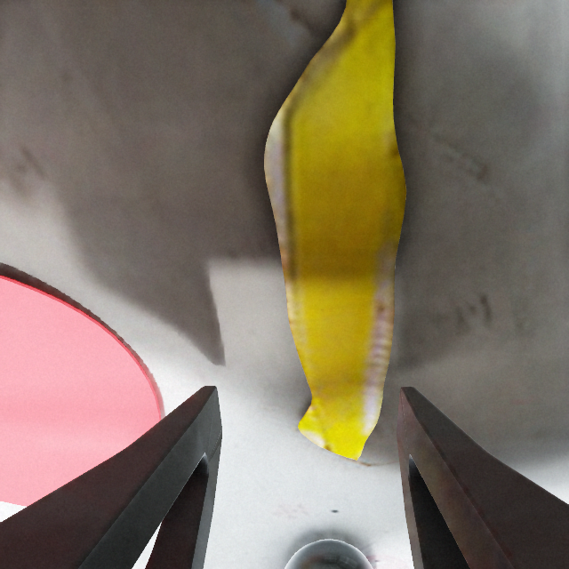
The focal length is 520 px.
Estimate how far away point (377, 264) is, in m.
0.100
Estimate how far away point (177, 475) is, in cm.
8.4
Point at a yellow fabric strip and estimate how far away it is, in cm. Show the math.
Location: (341, 173)
Opposite edges: (277, 235), (401, 226)
Span in pixels = sqrt((401 - 277)**2 + (235 - 226)**2) = 124 px
True span ~ 2.3 cm
Distance from the camera = focal length * true span / span in pixels = 520 * 2.3 / 124 = 9.6 cm
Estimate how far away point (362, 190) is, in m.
0.091
